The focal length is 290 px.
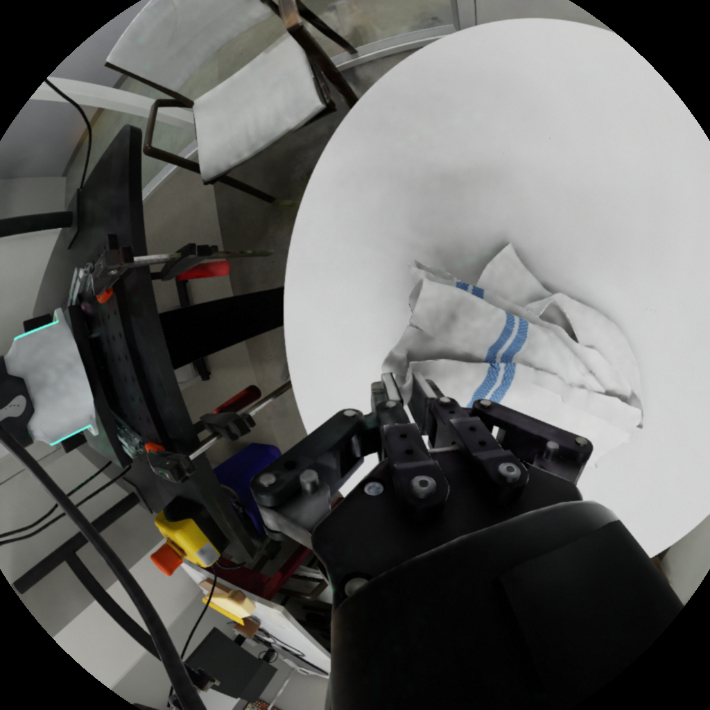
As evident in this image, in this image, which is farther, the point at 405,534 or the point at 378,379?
the point at 378,379

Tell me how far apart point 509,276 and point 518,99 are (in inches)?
7.95

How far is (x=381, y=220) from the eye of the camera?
0.884ft

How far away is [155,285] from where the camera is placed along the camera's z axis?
4.744ft

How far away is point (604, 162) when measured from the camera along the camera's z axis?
162 millimetres

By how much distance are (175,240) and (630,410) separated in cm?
182.6

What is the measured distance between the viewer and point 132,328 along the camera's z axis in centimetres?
24.2

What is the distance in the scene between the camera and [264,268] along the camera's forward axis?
3.736ft

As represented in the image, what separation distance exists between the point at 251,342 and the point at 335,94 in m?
1.16

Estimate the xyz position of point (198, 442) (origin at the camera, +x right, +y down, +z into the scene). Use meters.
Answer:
(-0.175, 0.098, 0.277)

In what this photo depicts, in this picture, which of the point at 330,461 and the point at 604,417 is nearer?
the point at 330,461

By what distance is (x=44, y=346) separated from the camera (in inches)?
7.75

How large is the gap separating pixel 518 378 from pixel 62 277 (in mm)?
714

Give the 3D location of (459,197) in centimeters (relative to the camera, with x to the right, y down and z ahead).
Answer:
(10.1, -15.3, 23.5)

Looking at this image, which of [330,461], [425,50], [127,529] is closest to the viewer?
[330,461]

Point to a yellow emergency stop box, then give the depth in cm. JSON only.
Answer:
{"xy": [188, 533], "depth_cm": 26.4}

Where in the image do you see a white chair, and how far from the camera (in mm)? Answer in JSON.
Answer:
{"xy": [258, 89], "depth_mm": 521}

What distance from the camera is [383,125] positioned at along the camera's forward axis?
0.768 feet

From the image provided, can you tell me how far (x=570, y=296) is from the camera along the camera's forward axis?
8.76 inches
